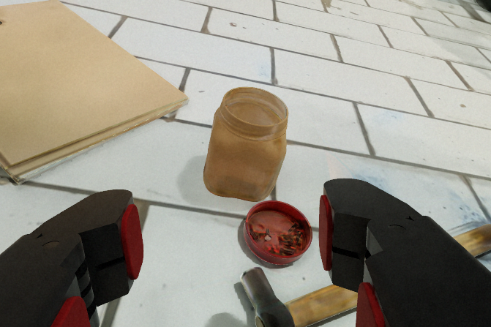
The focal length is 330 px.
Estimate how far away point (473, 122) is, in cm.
55.4
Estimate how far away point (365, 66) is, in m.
0.629
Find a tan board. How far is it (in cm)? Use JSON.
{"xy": [47, 95], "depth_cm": 37.3}
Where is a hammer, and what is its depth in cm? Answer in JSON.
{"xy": [283, 317], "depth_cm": 23.9}
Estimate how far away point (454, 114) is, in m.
0.561
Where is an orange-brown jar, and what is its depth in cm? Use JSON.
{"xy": [238, 162], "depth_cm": 29.4}
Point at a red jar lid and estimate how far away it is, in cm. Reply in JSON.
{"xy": [270, 216], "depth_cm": 32.8}
